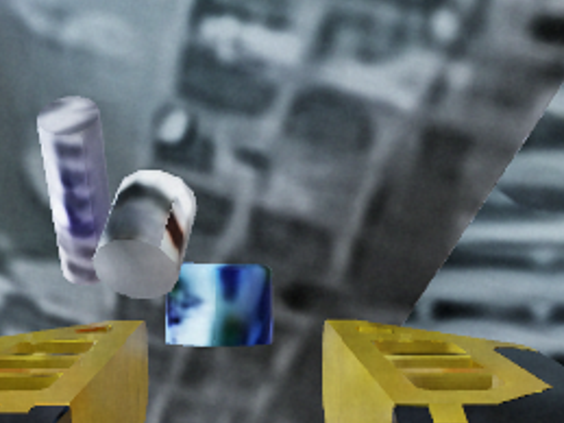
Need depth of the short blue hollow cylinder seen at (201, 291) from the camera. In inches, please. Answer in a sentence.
The distance from the camera to the short blue hollow cylinder seen at (201, 291) is 6.8 inches.

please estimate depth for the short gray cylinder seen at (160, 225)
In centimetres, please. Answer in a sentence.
The camera is separated from the short gray cylinder seen at (160, 225) by 16.9 centimetres.

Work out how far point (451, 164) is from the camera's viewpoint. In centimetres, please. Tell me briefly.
Point (451, 164) lies at roughly 16.8 centimetres from the camera.

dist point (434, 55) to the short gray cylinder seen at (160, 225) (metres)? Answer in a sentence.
Measured in 3D, the distance from point (434, 55) to the short gray cylinder seen at (160, 225) is 0.050 metres.

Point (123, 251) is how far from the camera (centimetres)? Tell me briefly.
The distance from the camera to point (123, 251) is 16.7 centimetres.

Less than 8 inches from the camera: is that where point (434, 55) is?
Yes.

